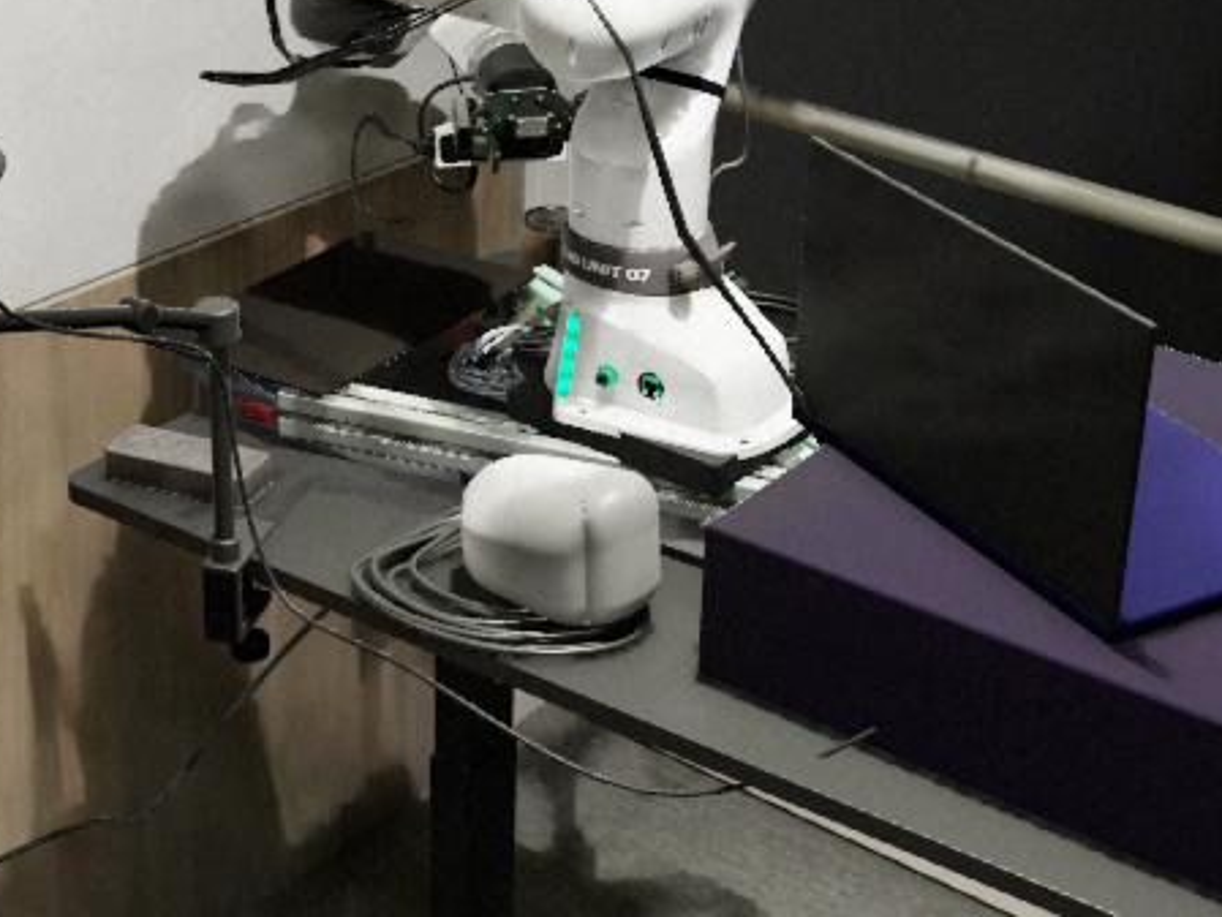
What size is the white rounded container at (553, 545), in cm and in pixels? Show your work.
Actual size ≈ 14.6 cm
Edge pixels: (463, 540), (658, 540)
Size in pixels = 658 − 463 = 195 px
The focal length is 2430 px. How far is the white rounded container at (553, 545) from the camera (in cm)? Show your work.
Distance from the camera = focal length × actual size / size in pixels = 2430 × 14.6 / 195 = 181.9 cm
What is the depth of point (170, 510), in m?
1.899
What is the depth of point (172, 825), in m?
2.761
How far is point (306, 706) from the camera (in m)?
2.904
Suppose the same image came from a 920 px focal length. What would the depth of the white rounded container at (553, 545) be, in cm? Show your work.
Distance from the camera = focal length × actual size / size in pixels = 920 × 14.6 / 195 = 68.9 cm
